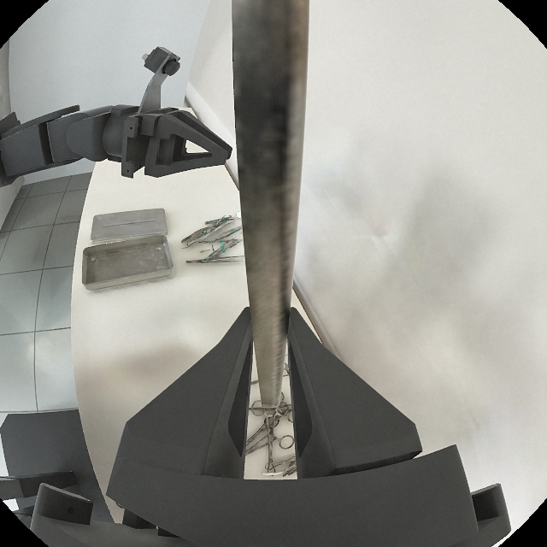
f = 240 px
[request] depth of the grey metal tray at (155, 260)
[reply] ~50 cm
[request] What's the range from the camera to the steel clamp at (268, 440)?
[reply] ~34 cm
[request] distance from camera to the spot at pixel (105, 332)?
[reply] ~37 cm
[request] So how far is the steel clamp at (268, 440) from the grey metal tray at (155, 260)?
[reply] ~43 cm
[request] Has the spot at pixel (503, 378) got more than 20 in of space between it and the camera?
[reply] no
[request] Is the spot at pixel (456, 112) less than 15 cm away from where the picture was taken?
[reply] no
